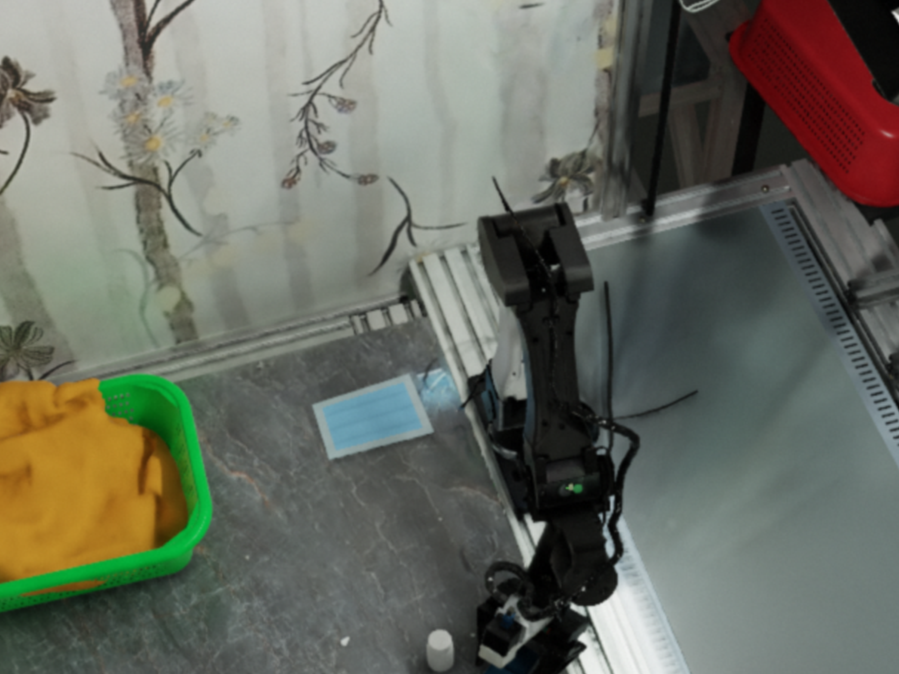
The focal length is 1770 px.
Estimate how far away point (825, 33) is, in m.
2.340
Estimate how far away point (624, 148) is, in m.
2.229
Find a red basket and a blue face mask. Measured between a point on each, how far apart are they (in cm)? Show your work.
Red basket: at (883, 154), depth ≈ 226.5 cm
Blue face mask: at (371, 415), depth ≈ 219.0 cm
Offset across the image ≈ 73.8 cm
Depth offset = 226.5 - 219.0 = 7.5 cm
Straight-line distance = sqrt(offset across the image^2 + depth offset^2) = sqrt(73.8^2 + 7.5^2) = 74.2 cm
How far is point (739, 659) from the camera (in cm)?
198.3
